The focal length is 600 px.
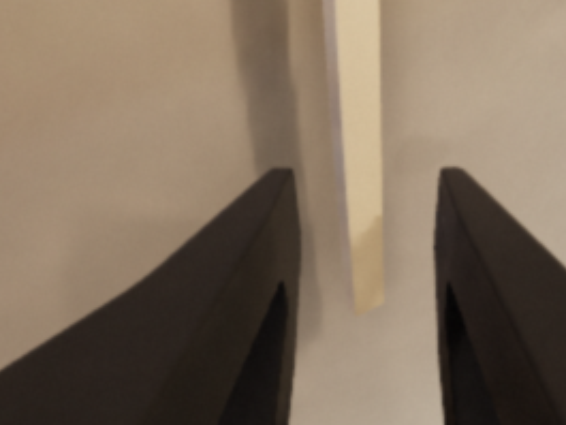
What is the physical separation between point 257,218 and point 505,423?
0.030m

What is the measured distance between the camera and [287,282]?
7.2cm

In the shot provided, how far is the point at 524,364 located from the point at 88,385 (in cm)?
2.7

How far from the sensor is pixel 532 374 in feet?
0.108

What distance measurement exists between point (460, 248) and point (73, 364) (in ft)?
0.122

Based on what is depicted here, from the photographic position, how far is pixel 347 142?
74 mm

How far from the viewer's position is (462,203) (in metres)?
0.060

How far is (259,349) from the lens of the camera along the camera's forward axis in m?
0.069

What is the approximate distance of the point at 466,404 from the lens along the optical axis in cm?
6.3

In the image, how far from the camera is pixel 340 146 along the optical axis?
7.5cm

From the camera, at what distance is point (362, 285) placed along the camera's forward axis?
95 mm

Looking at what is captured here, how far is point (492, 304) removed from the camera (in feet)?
0.142

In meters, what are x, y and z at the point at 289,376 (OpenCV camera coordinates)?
(0.000, 0.021, 0.074)

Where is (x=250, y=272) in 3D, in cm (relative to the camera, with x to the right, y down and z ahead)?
(-0.3, 0.5, 5.4)

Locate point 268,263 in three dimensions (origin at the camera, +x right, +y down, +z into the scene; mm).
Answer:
(-2, 5, 60)
